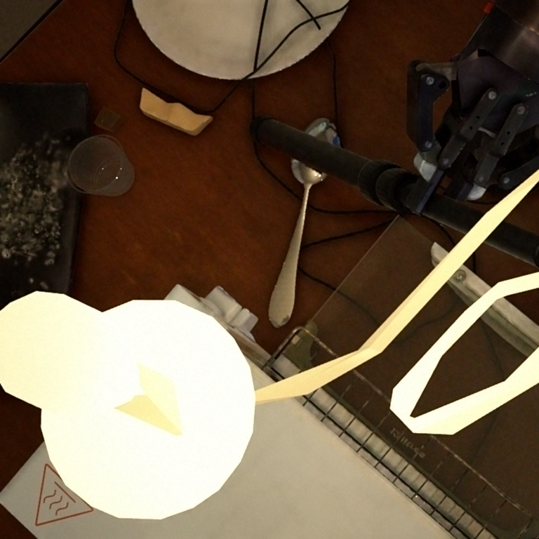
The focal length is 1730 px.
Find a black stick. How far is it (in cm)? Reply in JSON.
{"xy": [392, 182], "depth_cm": 127.4}
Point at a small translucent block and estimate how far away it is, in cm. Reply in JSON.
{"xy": [112, 118], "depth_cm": 161.7}
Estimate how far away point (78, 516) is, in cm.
135.0
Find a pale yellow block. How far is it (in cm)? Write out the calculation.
Position in the image: (176, 115)
Endpoints: (141, 100), (204, 127)
Span in the image = sqrt((204 - 141)^2 + (127 - 100)^2) = 69 px
Real span ≈ 6.5 cm
Depth = focal length * real span / span in the image = 1730 * 6.5 / 69 = 163.0 cm
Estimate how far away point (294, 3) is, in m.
1.62
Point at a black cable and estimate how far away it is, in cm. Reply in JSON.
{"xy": [175, 98], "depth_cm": 161.2}
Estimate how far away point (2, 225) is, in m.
1.62
